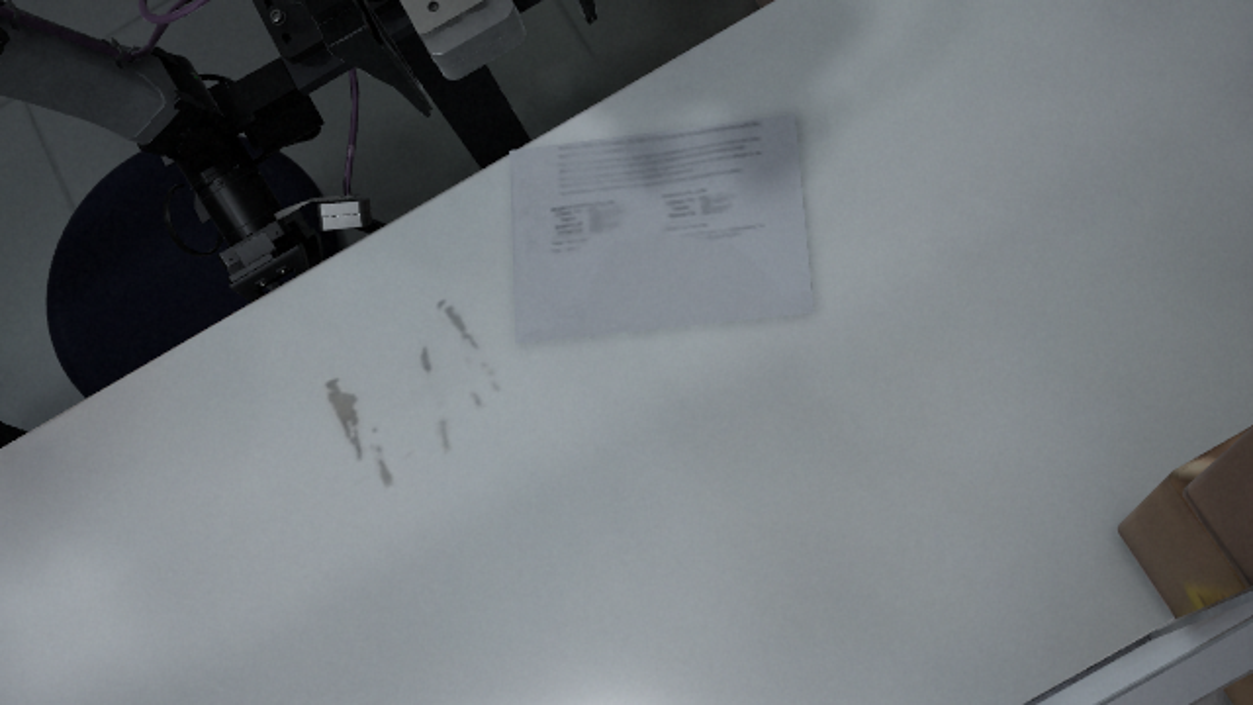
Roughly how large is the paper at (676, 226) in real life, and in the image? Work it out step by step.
Actual size ≈ 20.9 cm
Edge pixels: (513, 243), (804, 213)
Apparent size = √((804 - 513)² + (243 - 213)²) = 293 px
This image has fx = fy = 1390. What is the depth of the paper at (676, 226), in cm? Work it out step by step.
Depth = focal length × actual size / apparent size = 1390 × 20.9 / 293 = 99.2 cm
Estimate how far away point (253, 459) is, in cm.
99.9
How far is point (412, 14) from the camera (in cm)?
59.3
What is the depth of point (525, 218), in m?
1.008
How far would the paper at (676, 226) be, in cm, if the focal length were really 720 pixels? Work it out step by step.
Depth = focal length × actual size / apparent size = 720 × 20.9 / 293 = 51.4 cm
